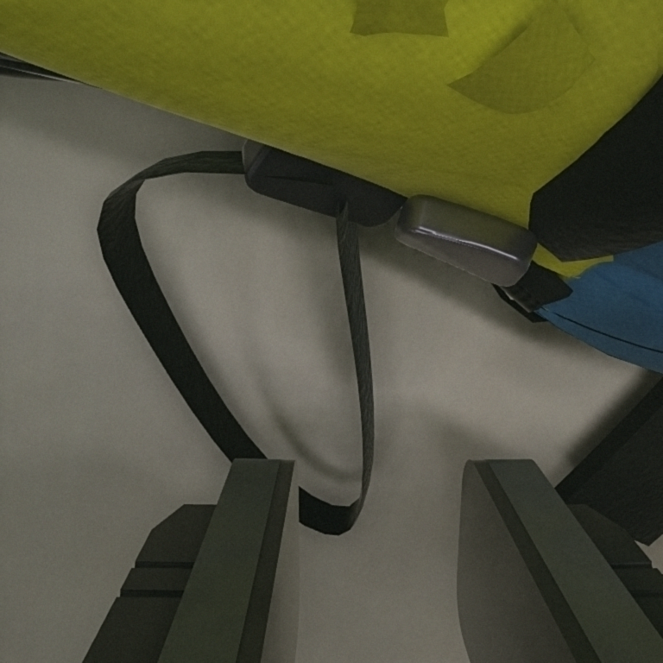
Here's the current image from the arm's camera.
remaining stroke from fingertips to the point at (180, 322): 0.033 m
L/R of the point at (71, 658) w.r.t. gripper: left
alignment offset from the gripper's centerline to the point at (180, 322): left 0.028 m, up 0.019 m
remaining end effector advance to the point at (71, 658): 0.043 m
the point at (39, 391) distance from fingertips: 0.062 m
